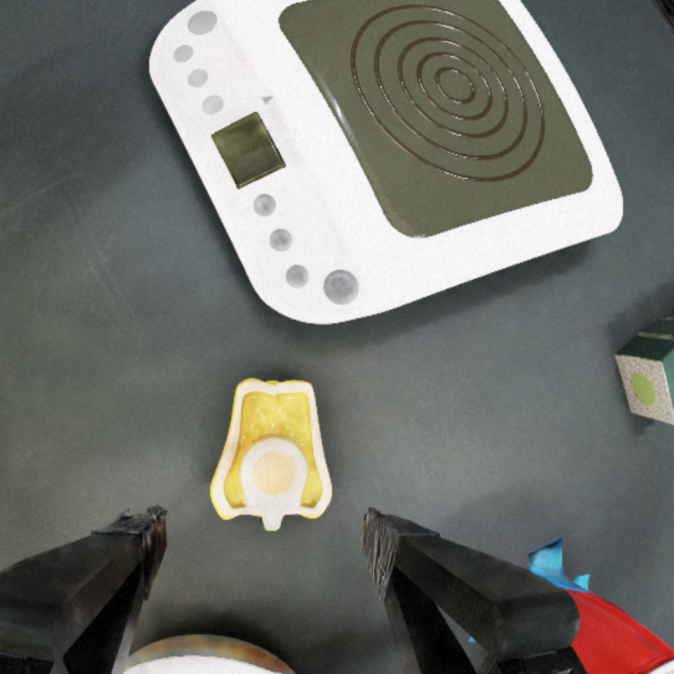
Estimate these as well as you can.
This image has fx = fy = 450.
Could you check which is nearer to the camera, the dark green block seen at x=655, y=367 or point x=669, y=447?
The dark green block seen at x=655, y=367 is closer to the camera.
Could you check which is nearer to the camera, point x=658, y=408 or point x=280, y=458?
Point x=280, y=458 is closer to the camera.
Could you check which is nearer to the camera, point x=425, y=611 or point x=189, y=342?
Point x=425, y=611 is closer to the camera.
Could you check which is nearer to the camera, point x=535, y=580 or the white toy cooker seen at x=352, y=158?
Point x=535, y=580 is closer to the camera.
